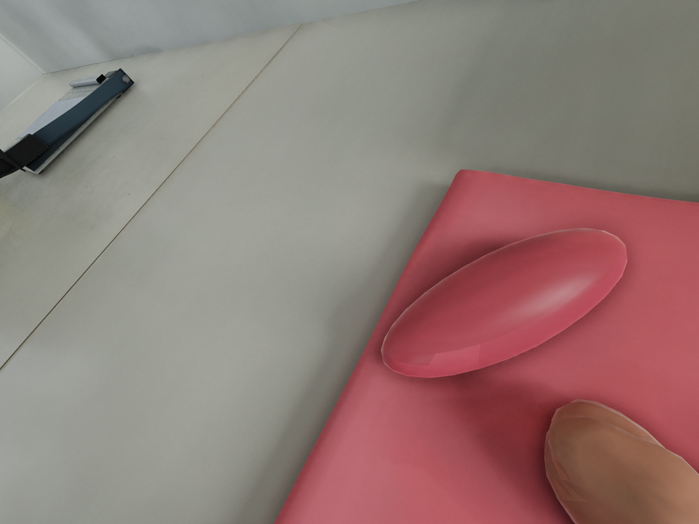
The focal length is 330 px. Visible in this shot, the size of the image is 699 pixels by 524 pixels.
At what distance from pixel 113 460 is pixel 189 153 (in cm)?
32.0

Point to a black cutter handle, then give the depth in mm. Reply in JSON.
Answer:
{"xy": [17, 155], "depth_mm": 547}

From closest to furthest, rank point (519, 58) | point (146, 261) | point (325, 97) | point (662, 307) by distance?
point (662, 307) → point (519, 58) → point (146, 261) → point (325, 97)

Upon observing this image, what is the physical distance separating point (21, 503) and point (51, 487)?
2.7 centimetres

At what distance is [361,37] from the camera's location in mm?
376

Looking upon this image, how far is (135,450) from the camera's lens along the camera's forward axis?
209 millimetres

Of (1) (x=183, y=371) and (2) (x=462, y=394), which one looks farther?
(1) (x=183, y=371)

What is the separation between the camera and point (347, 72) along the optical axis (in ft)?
1.141

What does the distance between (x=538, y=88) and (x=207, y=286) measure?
283mm

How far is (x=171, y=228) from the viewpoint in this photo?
0.328 m

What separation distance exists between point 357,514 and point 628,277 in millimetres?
137

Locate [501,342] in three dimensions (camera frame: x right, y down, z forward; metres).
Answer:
(0.051, 0.027, 0.110)

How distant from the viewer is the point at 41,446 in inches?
9.64

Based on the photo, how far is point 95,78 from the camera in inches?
24.82

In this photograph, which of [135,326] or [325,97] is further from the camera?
[325,97]

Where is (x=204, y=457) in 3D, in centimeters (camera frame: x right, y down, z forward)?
(-8.2, 11.1, 18.8)

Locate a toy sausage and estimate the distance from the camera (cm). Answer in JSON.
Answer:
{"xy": [575, 279], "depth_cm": 10.8}

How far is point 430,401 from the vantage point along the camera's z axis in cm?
13.3

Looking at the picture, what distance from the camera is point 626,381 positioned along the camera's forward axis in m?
0.112
